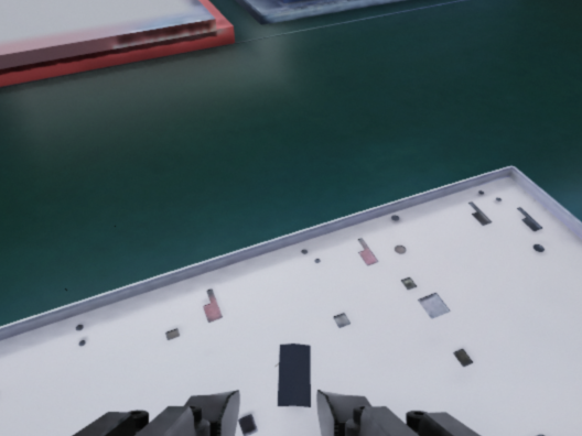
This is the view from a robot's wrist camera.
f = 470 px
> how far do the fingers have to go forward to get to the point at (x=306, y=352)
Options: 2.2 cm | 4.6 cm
4.6 cm
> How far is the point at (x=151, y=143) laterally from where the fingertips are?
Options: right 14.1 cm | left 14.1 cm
left 14.1 cm
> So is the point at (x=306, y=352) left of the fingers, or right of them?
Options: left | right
right
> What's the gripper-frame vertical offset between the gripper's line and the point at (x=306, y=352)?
Up 1.0 cm
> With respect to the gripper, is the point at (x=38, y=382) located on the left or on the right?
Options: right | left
left
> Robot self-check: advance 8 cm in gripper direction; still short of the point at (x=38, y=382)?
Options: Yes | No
No
